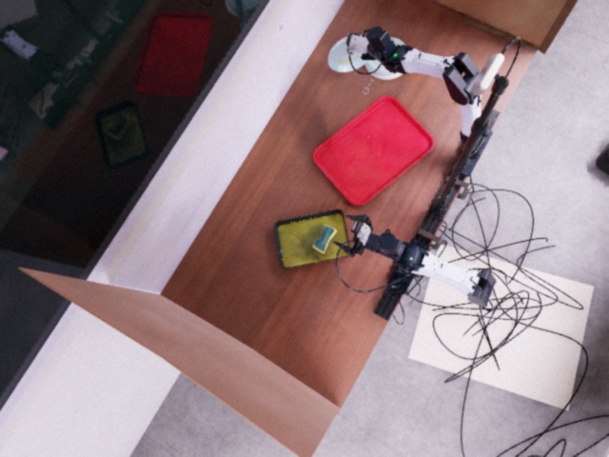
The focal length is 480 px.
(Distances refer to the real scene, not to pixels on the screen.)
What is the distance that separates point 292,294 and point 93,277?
0.686 m

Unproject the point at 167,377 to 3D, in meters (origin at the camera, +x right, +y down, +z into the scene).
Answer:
(-0.679, 0.741, 2.394)

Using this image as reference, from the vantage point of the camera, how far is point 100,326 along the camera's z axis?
5.240 ft

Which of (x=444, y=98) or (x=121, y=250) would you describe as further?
(x=444, y=98)

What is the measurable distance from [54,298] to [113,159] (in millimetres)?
447

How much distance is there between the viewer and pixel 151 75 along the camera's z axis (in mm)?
1308

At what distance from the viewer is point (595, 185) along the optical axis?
2458 mm

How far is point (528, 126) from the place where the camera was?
2581 millimetres

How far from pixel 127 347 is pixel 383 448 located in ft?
4.241

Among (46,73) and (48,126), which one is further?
(48,126)

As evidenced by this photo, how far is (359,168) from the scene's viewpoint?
73.74 inches

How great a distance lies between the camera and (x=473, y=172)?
2.562m

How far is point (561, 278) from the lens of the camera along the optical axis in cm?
236.1

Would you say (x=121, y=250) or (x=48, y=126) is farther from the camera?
(x=121, y=250)

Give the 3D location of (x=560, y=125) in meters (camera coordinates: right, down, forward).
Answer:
(1.363, -0.549, 2.558)

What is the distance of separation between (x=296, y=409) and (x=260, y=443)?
1.267 metres

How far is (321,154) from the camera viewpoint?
6.266 ft

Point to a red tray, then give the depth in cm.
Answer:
[369,145], 189.1 cm
